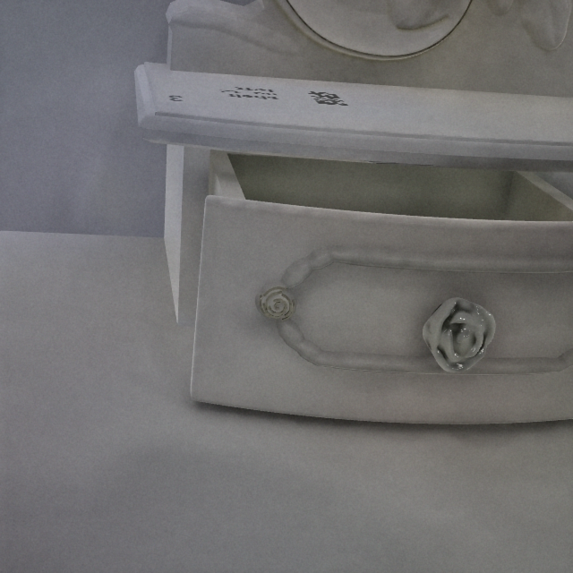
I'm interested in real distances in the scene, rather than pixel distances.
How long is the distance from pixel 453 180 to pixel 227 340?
0.164 m

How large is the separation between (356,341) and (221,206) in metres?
0.066

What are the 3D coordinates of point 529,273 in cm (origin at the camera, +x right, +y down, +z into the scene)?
(8.4, -0.4, 37.3)

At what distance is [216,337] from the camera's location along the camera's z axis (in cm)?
38.0

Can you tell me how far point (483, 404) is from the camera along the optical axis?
1.278ft

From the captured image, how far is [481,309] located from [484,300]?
0.058ft

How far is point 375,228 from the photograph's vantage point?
0.361 m

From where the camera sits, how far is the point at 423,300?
1.217 feet

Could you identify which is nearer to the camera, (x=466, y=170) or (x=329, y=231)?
(x=329, y=231)

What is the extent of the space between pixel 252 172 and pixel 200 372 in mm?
127

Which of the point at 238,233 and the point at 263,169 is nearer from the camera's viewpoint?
the point at 238,233

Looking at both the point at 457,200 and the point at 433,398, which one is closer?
the point at 433,398

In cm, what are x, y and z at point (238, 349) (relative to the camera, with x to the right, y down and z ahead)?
(-1.7, 2.2, 38.0)

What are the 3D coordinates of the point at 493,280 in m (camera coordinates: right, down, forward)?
(0.071, -0.002, 0.372)

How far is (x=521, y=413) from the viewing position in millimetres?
395

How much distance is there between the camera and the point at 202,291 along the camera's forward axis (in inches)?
14.77

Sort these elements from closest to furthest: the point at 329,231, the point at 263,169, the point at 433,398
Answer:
the point at 329,231 < the point at 433,398 < the point at 263,169

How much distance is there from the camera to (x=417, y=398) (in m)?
0.385

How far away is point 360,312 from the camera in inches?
14.63

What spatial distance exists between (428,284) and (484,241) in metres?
0.024

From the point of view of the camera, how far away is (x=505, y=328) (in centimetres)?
38.0

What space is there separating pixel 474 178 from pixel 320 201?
71 mm

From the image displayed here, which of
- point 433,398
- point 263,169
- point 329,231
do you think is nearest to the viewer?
point 329,231
